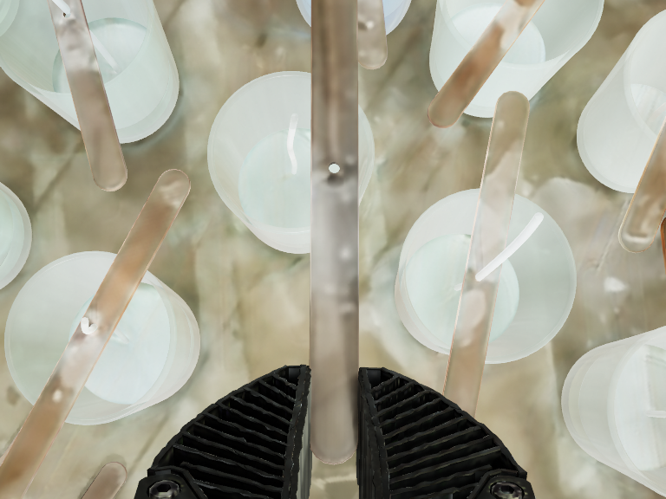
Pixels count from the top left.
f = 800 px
Tell me if point (288, 194) is farther away than point (102, 346). yes
Point (357, 230) and point (514, 473): which is further from the camera? point (357, 230)
From this vantage point, how far off is point (178, 459)? I need it in mm. 144 millimetres
How far does the camera sit from point (132, 44)? I need it in mm. 323 millimetres
